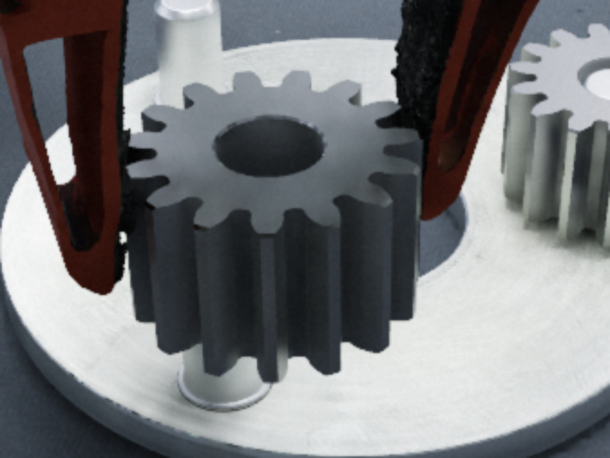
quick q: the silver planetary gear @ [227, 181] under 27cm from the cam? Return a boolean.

true

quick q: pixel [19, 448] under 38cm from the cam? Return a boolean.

true

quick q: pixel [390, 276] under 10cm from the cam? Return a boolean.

false

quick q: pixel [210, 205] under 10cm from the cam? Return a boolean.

false

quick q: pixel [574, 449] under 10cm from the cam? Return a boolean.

false

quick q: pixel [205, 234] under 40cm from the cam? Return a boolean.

true

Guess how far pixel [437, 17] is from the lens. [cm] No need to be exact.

about 22cm

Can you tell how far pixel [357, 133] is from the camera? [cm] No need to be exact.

about 23cm

